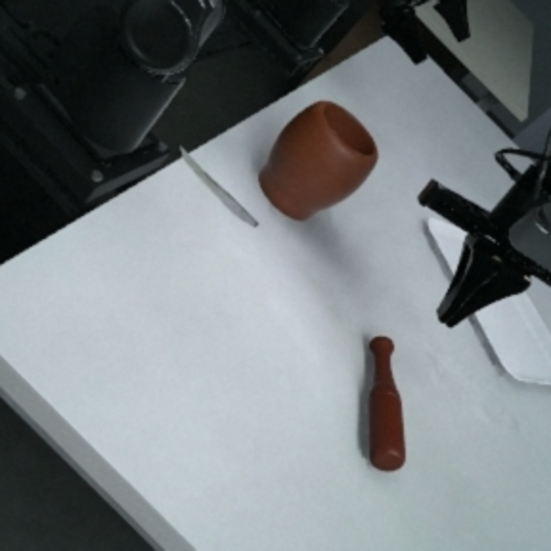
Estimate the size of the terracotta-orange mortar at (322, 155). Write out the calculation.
Actual size ≈ 13.1 cm
Endpoints: (273, 205), (358, 120)
Size in the image = √((358 − 273)² + (205 − 120)²) = 120 px
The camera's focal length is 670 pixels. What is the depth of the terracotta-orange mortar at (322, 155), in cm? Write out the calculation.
Depth = focal length × actual size / size in the image = 670 × 13.1 / 120 = 73.1 cm
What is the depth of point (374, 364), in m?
0.650
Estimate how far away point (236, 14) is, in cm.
106.3
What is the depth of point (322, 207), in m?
0.724
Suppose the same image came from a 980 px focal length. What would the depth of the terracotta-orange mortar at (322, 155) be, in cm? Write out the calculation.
Depth = focal length × actual size / size in the image = 980 × 13.1 / 120 = 107.0 cm
